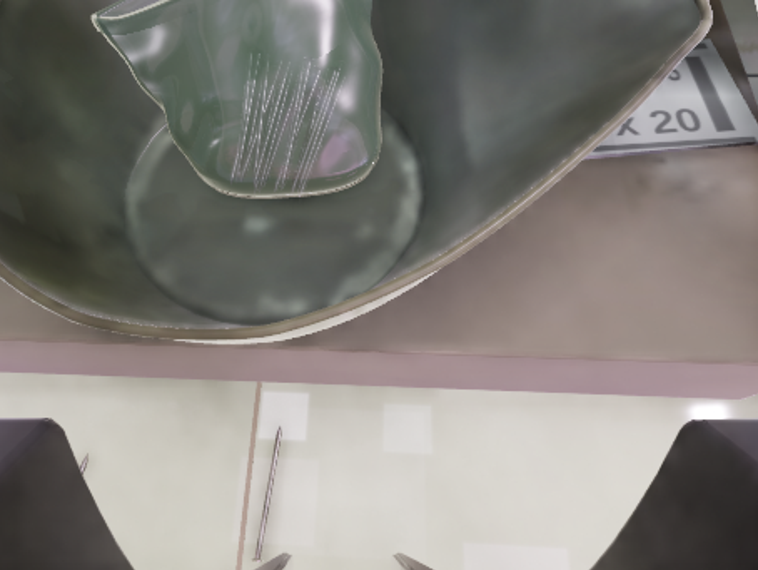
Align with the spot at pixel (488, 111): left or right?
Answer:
I'd say right.
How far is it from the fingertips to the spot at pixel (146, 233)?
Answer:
209 mm.
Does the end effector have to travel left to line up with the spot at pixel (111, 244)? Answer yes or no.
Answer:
yes
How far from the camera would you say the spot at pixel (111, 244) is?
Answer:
I'd say 253 mm.
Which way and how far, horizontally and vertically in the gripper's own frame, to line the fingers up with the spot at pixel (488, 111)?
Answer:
Move 76 mm to the right and 105 mm up.
